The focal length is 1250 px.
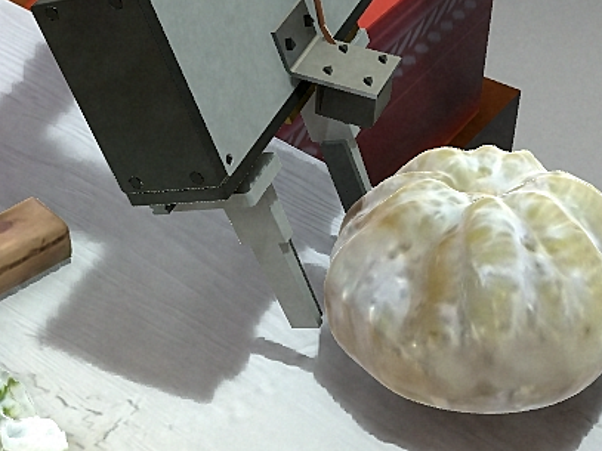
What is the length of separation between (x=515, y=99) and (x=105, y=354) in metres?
0.659

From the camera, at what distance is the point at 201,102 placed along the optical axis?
422 millimetres

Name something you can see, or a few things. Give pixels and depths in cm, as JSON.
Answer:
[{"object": "peeled pale yellow pomelo", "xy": [437, 255], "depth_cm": 46.3}]

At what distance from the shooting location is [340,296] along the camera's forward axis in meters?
0.485

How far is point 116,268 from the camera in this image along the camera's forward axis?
583 millimetres

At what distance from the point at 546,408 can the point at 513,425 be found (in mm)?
17

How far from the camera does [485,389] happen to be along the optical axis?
0.464 meters

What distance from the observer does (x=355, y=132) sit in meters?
0.539

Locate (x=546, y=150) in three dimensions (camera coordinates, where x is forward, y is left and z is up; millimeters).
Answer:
(2009, -391, 120)

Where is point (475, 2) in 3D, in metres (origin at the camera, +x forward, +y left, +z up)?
(0.992, -0.137, 0.175)

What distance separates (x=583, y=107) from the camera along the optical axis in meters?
2.098

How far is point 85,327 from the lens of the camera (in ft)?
1.816

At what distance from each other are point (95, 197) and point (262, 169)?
18.4cm

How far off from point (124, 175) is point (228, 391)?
124 millimetres

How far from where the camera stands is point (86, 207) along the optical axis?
0.616m
